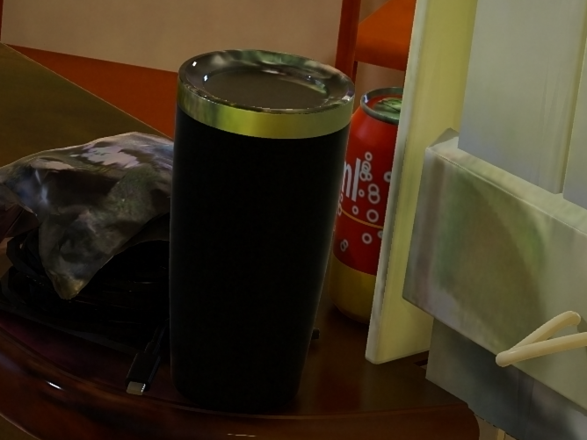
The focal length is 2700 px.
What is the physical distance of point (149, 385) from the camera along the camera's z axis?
137.4 centimetres

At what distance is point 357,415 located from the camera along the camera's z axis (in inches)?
55.64

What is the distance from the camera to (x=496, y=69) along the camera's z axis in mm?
1376

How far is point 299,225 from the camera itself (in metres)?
1.350

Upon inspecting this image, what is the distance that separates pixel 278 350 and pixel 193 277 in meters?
0.058

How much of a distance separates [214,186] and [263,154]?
32mm

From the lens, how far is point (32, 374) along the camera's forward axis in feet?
4.685

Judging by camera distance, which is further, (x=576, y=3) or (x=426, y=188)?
(x=426, y=188)

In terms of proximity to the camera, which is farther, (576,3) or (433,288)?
(433,288)

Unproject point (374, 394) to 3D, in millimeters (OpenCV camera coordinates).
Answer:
(43, 93, 1435)

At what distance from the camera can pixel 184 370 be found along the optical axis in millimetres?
1396

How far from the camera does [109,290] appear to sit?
1.424 metres

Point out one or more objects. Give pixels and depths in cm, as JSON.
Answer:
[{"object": "black tumbler", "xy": [270, 263], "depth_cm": 135.3}, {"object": "crumpled bag", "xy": [104, 248], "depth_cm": 142.7}]

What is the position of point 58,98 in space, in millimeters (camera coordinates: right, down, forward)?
(-156, -80, 1795)

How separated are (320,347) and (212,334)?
0.402ft

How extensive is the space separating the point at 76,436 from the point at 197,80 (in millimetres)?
202

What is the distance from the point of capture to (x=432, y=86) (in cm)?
141.0
